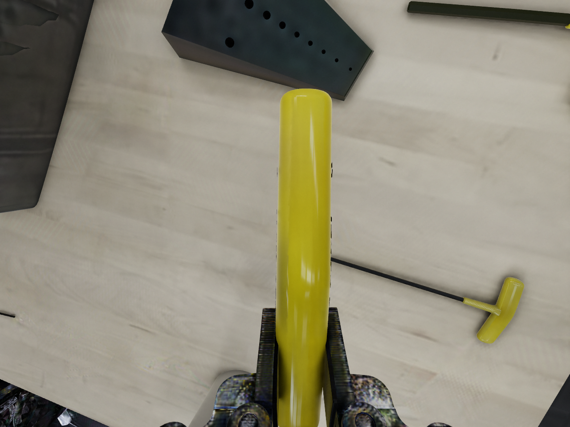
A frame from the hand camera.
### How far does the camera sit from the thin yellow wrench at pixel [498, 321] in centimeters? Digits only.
31.6

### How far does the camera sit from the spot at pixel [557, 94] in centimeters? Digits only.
27.0

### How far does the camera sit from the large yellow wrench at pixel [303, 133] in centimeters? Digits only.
8.9

